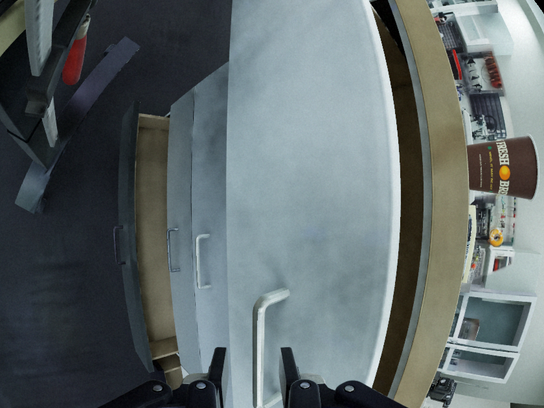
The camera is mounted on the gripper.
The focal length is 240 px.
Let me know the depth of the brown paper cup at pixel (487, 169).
It's roughly 221 mm from the lens.
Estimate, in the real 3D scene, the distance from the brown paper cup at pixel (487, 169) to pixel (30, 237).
Somewhere around 1055 mm.
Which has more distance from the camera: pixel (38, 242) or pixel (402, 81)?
The farther one is pixel (38, 242).
